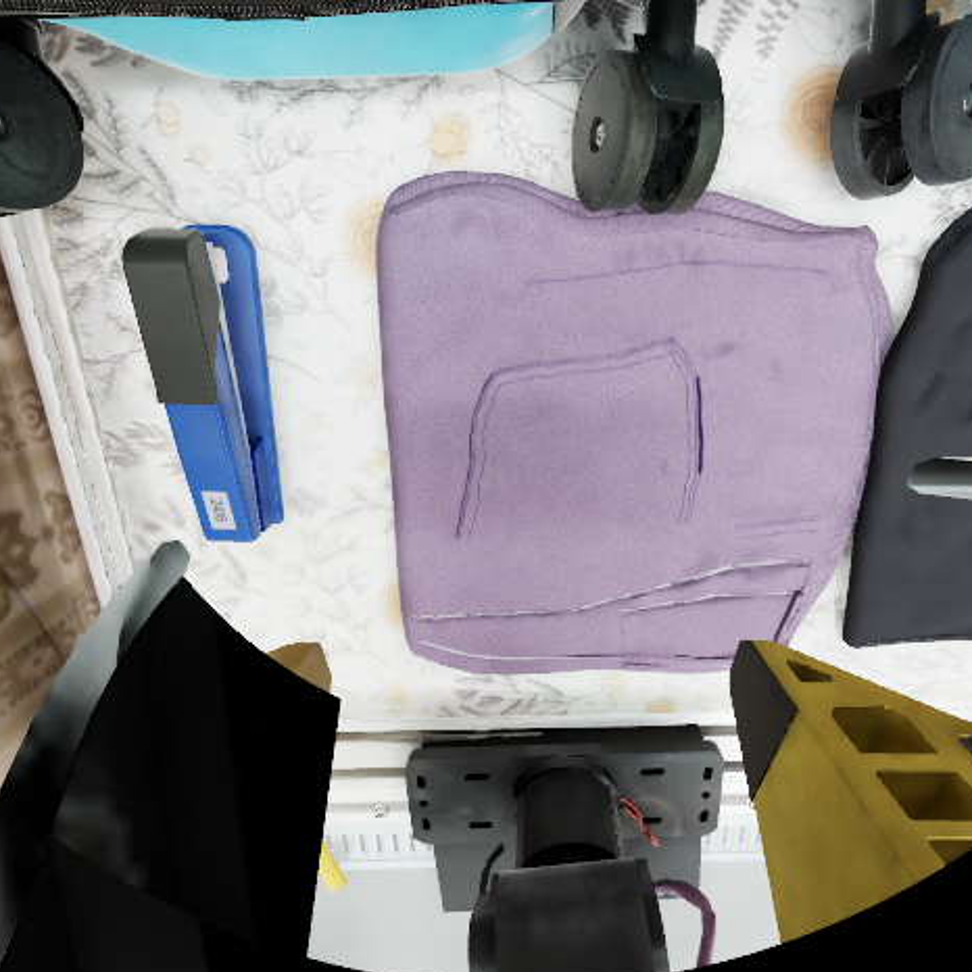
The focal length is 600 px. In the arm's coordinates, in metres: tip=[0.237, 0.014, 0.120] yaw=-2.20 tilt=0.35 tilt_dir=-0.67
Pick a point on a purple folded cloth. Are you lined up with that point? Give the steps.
Purple folded cloth: pixel (687, 395)
Where the gripper would land: (527, 421)
Gap right in the image ≈ 0.083 m
Gap up in the image ≈ 0.013 m
Image right, in the arm's axes = (cos(yaw), sin(yaw)) = (cos(-2.20), sin(-2.20)) = (-0.589, -0.808)
Image up, in the arm's axes = (-sin(yaw), cos(yaw)) = (0.808, -0.589)
Move = gap right × image right + gap up × image up = 0.083 × (-0.589, -0.808) + 0.013 × (0.808, -0.589) = (-0.038, -0.075) m
Target = tip + move = (0.237, 0.014) + (-0.038, -0.075) = (0.199, -0.061) m
Distance to move = √((-0.038)² + (-0.075)²) = 0.084 m
Lined up (within 0.02 m)? 0.084 ≥ 0.02, so no
